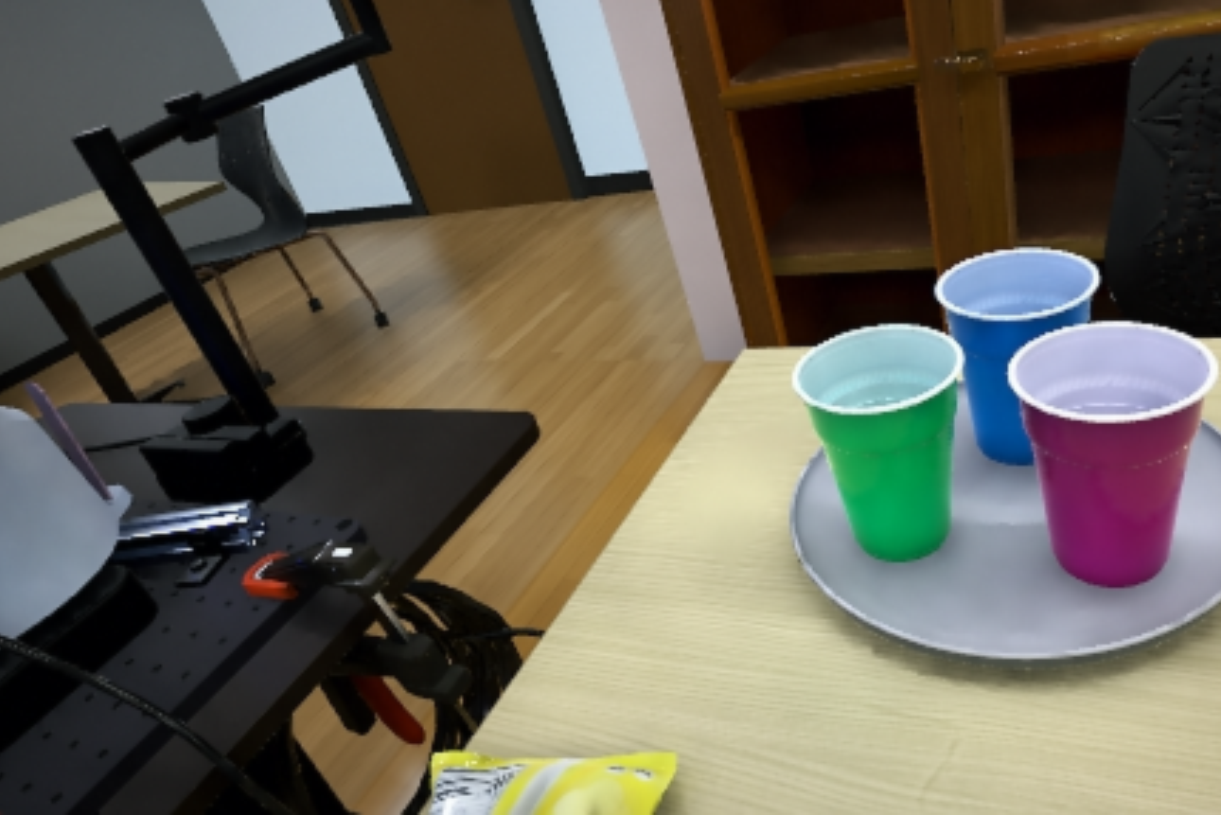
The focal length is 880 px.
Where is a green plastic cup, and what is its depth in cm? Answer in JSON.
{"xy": [904, 407], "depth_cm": 44.0}
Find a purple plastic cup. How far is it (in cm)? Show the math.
Location: (1120, 410)
Edge pixels: (1061, 564), (1126, 320)
Apparent size = sqrt((1126 - 1061)^2 + (564 - 320)^2) = 253 px
True size: about 13.3 cm
Depth = focal length * true size / apparent size = 880 * 13.3 / 253 = 46.3 cm
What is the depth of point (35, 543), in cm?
48.3
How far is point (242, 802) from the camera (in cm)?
52.6
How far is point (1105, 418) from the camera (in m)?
0.391
